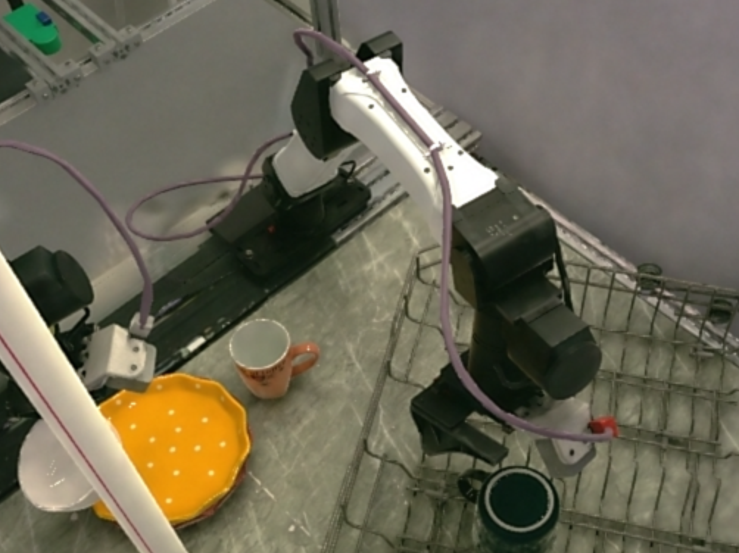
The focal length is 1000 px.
**The orange-brown mug near (249, 355) vs the dark green mug near (513, 543): is the first one nearer the camera?
(A) No (B) Yes**
A

**At what distance from the camera does the surface at (598, 71) appear?
(A) 75.3 cm (B) 116.8 cm**
B

**From where the camera is, is the surface at (561, 321) the more distant one compared to the wire dish rack near (714, 312)?
(A) Yes (B) No**
B

**What's the camera's distance to the surface at (605, 5)?
(A) 154.9 cm (B) 109.7 cm**
B

**Depth estimate for the surface at (557, 91), please.
(A) 81.9 cm (B) 124.9 cm (C) 190.4 cm (D) 53.7 cm**
B

